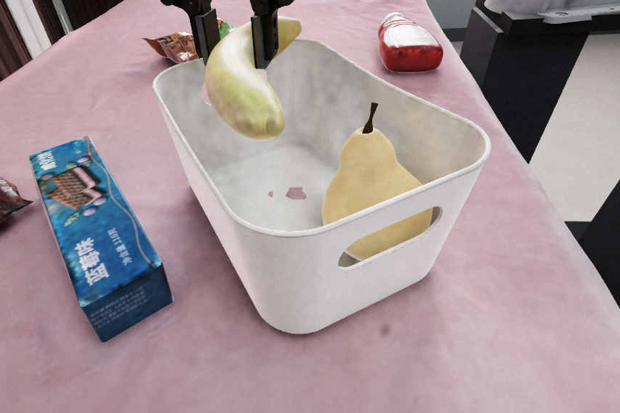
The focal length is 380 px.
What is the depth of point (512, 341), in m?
0.244
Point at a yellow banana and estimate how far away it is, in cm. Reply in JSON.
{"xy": [261, 118], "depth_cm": 18.7}
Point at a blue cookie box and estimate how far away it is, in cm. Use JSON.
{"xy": [110, 279], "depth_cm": 25.1}
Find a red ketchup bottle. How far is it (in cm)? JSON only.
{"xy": [415, 53], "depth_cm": 51.4}
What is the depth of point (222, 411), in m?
0.226
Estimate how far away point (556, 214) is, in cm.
32.2
